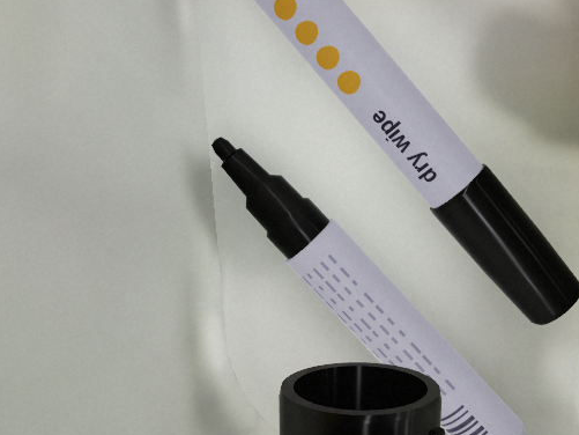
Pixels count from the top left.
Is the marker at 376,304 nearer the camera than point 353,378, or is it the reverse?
point 353,378
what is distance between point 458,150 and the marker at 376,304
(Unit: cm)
about 4.4 centimeters
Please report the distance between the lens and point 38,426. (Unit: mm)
about 167 millimeters
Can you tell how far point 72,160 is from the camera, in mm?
about 177 millimeters
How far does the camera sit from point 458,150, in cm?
about 22.0 centimeters
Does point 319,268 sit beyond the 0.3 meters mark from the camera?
no
